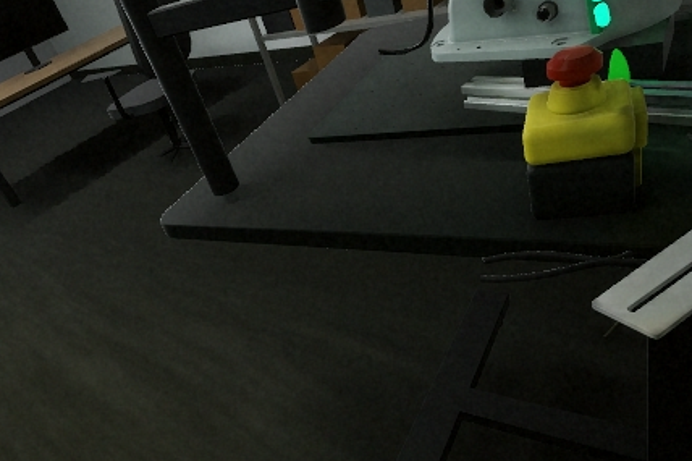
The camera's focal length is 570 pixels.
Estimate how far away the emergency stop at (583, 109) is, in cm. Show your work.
Physical size ≈ 11.6 cm
Endpoints: (578, 45), (592, 215)
Apparent size = √((592 − 578)² + (215 − 45)²) = 171 px
Distance from the camera = focal length × physical size / apparent size = 570 × 11.6 / 171 = 38.7 cm
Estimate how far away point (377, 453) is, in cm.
125.3
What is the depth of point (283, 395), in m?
1.490
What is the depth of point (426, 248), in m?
0.458
